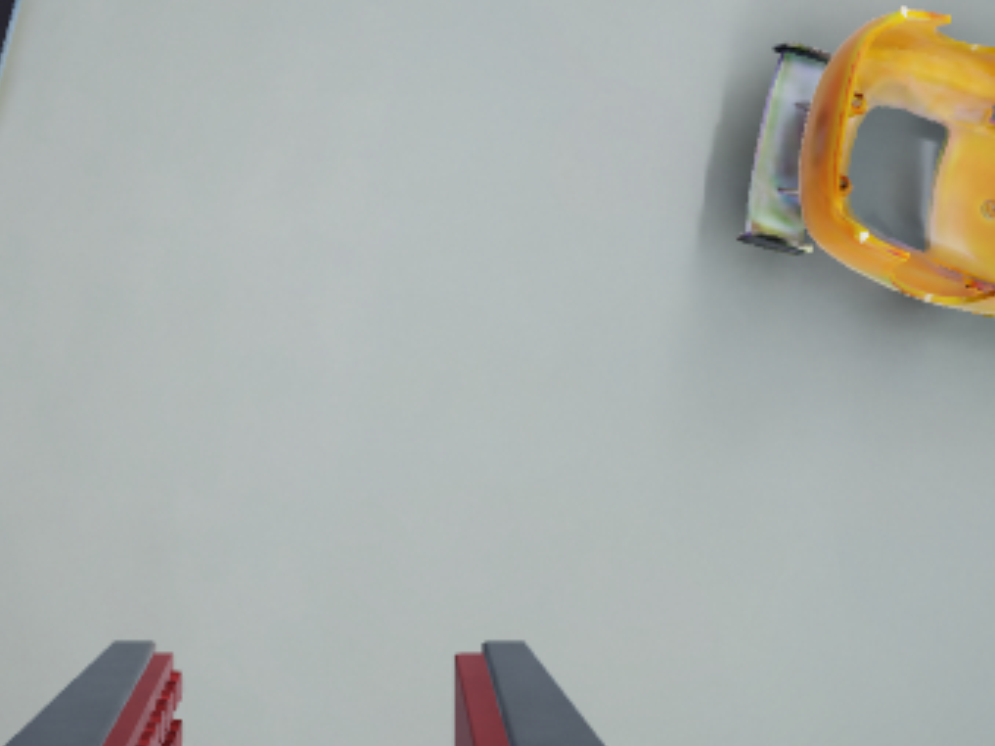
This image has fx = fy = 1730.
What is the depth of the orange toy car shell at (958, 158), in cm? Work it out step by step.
Real span ≈ 5.5 cm
Endpoints: (922, 299), (987, 47)
Span in pixels = √((987 − 922)² + (299 − 47)²) = 260 px
Distance from the camera = focal length × real span / span in pixels = 1730 × 5.5 / 260 = 36.6 cm
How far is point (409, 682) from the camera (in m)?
0.364
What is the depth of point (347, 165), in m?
0.382
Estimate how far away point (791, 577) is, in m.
0.367
